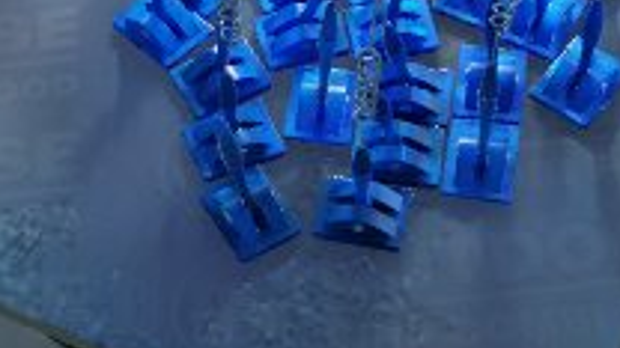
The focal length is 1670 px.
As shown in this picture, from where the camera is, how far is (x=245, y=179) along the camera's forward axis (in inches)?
31.99

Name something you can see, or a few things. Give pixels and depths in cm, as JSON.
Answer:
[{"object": "blue stand", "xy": [576, 93], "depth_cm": 85.4}]

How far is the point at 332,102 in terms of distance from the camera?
848 millimetres

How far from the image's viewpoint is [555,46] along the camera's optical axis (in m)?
0.877

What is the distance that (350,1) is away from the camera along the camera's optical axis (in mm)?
893

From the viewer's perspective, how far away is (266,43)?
879 millimetres

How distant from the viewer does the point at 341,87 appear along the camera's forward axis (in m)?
0.852

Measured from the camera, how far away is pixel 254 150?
0.842 m

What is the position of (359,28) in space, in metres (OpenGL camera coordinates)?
(0.026, 0.077, -0.883)

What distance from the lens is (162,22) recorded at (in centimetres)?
87.5
